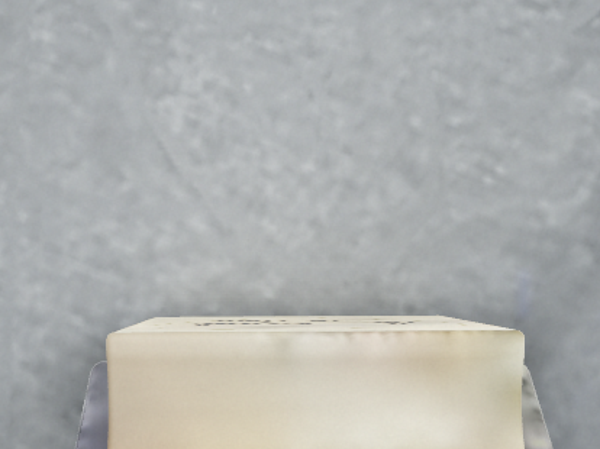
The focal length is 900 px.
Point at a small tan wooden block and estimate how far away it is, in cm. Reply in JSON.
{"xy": [363, 385], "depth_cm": 10.9}
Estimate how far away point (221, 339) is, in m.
0.108
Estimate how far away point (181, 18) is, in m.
0.159
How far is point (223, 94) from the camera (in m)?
0.158
